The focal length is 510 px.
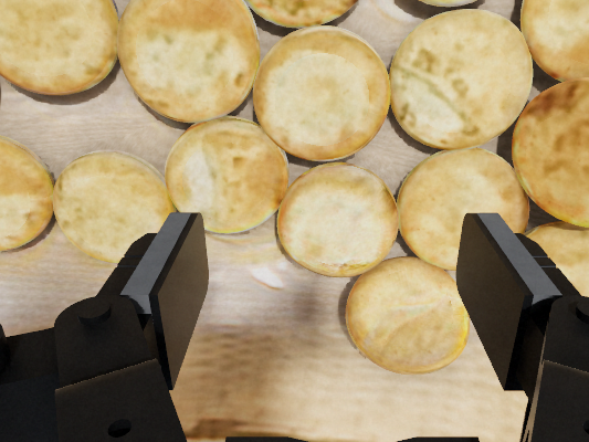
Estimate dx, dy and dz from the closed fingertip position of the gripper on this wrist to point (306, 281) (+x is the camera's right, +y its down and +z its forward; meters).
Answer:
(0.001, 0.046, 0.320)

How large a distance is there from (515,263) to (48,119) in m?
0.38

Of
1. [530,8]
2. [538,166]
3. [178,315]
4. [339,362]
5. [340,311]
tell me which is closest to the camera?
[178,315]

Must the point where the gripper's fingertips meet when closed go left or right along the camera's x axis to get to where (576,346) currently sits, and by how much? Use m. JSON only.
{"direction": "right", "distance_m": 0.032}

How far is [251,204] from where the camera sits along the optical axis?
0.39 meters

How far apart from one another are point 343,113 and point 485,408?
24.1 cm

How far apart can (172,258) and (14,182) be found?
13.33 inches

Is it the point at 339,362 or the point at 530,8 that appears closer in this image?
the point at 530,8

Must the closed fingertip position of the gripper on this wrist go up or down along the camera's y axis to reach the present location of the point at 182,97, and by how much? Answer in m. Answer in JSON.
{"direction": "up", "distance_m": 0.092}

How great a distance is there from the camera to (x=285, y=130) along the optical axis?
363mm

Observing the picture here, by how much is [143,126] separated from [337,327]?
225mm

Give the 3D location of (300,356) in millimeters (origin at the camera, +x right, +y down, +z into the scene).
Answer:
(5, 108, 408)

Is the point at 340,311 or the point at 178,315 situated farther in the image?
the point at 340,311

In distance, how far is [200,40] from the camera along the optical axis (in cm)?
33.9

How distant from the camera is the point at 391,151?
15.53 inches

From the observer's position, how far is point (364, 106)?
35.3 centimetres

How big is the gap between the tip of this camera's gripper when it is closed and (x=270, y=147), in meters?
0.26

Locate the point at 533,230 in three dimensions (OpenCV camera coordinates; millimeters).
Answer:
(182, 7, 382)

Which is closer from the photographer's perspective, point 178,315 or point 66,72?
point 178,315

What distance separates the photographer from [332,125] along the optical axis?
0.36 metres

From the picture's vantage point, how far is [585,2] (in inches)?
12.08

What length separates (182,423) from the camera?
1.187 feet

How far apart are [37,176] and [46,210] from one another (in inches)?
1.13

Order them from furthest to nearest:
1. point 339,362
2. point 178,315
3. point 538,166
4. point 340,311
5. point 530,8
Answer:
point 340,311, point 339,362, point 538,166, point 530,8, point 178,315

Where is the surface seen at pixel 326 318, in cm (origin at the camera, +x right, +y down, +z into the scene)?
(2.7, 8.3, 43.4)

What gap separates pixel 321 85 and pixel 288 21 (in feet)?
0.15

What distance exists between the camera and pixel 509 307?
9.3 cm
